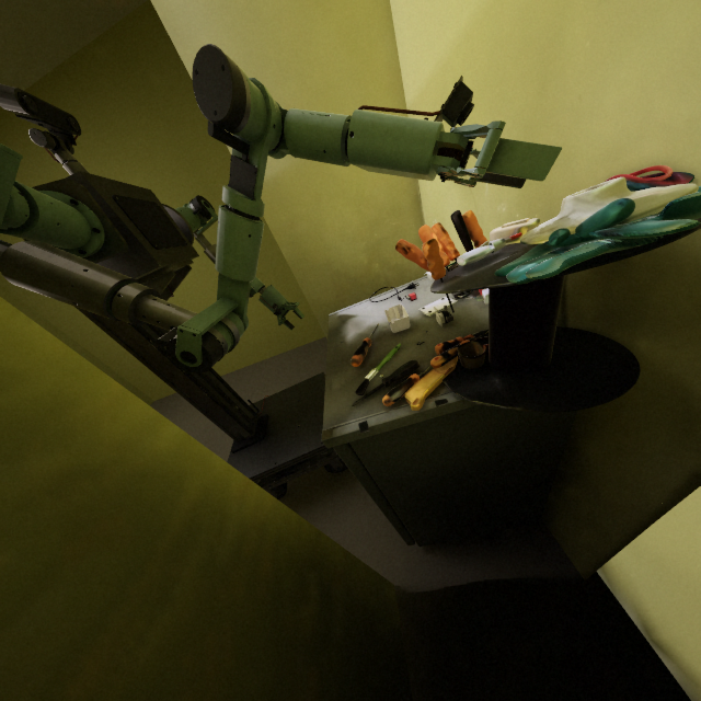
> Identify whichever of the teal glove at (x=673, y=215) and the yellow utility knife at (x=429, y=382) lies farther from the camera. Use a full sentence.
Between the teal glove at (x=673, y=215) and the yellow utility knife at (x=429, y=382), the object deeper in the scene is the yellow utility knife.
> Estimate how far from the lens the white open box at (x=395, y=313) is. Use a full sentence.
The photo places the white open box at (x=395, y=313) at a depth of 646 mm.
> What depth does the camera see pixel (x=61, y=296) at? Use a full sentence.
Seen from the camera, pixel (x=61, y=296) lies at a depth of 300 mm.
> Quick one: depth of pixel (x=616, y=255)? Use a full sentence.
The photo places pixel (x=616, y=255) at a depth of 175 mm.
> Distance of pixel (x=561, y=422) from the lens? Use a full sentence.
The camera sees pixel (x=561, y=422) at a depth of 428 mm.
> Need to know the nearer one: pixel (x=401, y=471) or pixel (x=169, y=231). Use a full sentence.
Of pixel (x=401, y=471) and pixel (x=169, y=231), the camera is closer to pixel (x=401, y=471).
